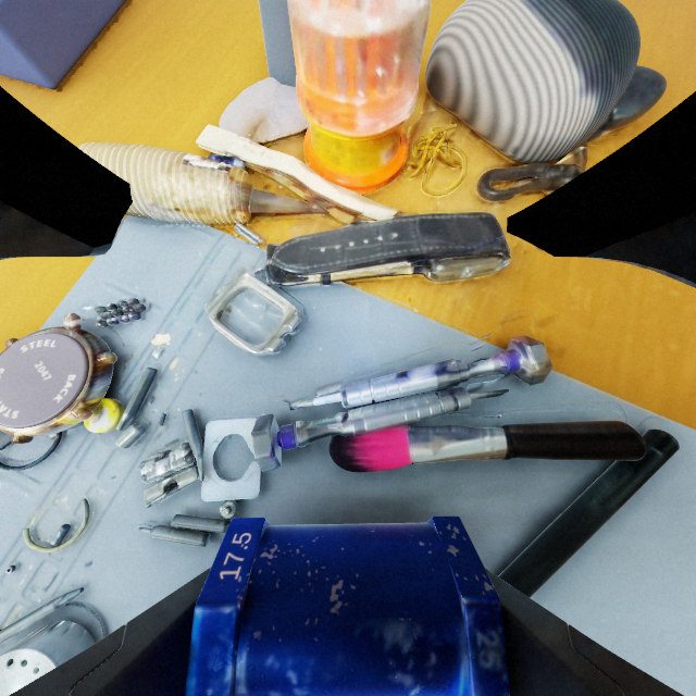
**What's the distance between the black leather watch strap @ (335, 258) and the pink tipped brush @ (344, 451)?**
~3.4 in

**The striped rounded pouch @ (533, 66) is less than 8.5 in from camera, true?**
Yes

**I want to know how far the point at (60, 567) is from the camera.**
~4.1 in

**How far is the round watch @ (69, 360) from where the picture was taken?**
~4.3 in

**What's the distance from my viewpoint to the pink tipped brush @ (344, 451)?**
~4.3 in

